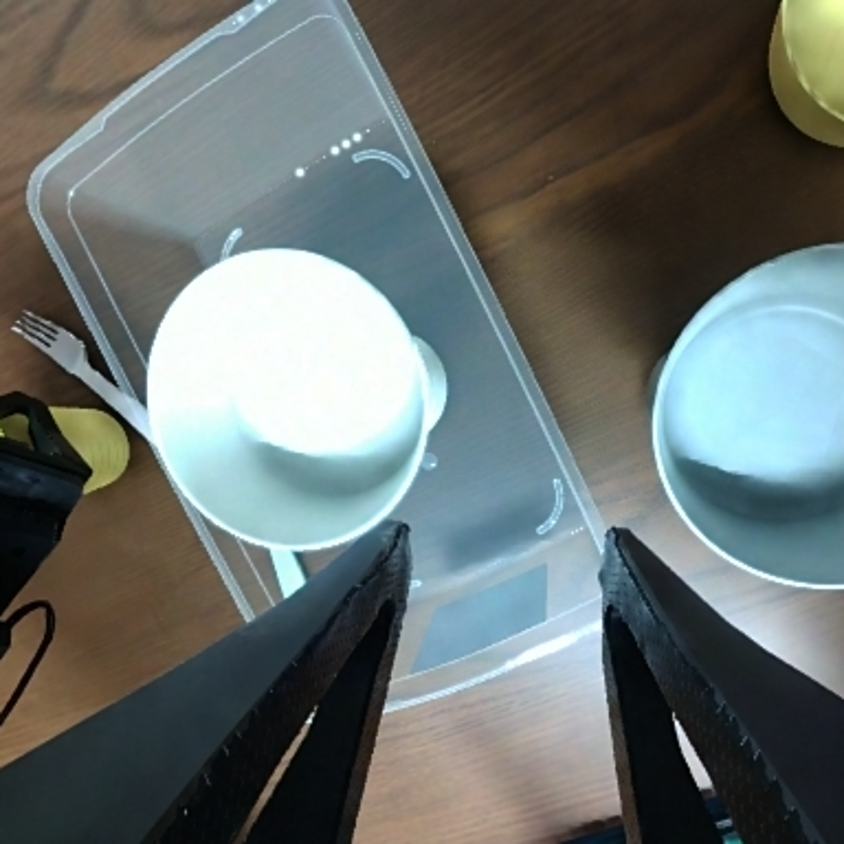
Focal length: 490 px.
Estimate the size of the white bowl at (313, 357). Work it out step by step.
Real size: about 12.1 cm
Opposite edges: (289, 248), (289, 548)
Size in the image = 548 - 248 = 300 px
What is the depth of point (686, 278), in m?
0.291
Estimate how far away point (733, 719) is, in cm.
4.4
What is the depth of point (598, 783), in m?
0.340
